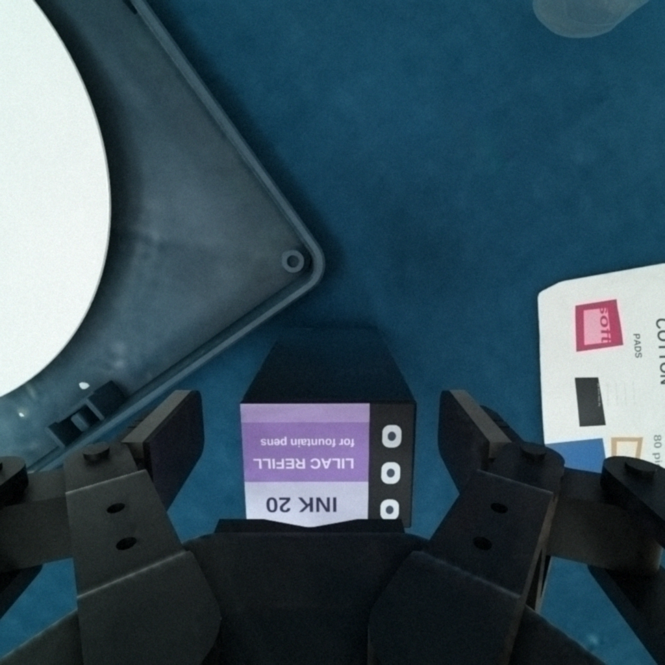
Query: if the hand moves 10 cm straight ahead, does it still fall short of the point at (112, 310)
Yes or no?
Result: no
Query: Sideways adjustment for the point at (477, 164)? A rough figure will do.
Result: right: 7 cm
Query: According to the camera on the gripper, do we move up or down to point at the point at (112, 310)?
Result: up
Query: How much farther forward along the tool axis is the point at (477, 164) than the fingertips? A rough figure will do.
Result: 7 cm
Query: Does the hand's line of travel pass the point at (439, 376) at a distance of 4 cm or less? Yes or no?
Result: no
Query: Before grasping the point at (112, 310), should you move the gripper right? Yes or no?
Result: no
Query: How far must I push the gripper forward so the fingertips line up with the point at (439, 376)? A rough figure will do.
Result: 7 cm
